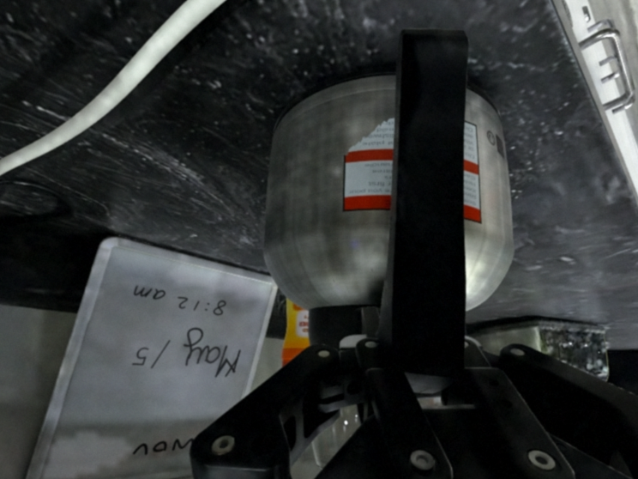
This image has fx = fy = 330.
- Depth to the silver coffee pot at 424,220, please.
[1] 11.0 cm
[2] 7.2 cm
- [1] 11.0 cm
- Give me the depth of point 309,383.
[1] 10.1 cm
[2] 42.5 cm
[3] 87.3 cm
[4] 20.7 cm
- [1] 10.1 cm
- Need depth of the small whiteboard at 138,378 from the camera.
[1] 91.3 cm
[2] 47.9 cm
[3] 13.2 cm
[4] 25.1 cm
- [2] 47.9 cm
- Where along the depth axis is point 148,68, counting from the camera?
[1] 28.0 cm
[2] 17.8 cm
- [2] 17.8 cm
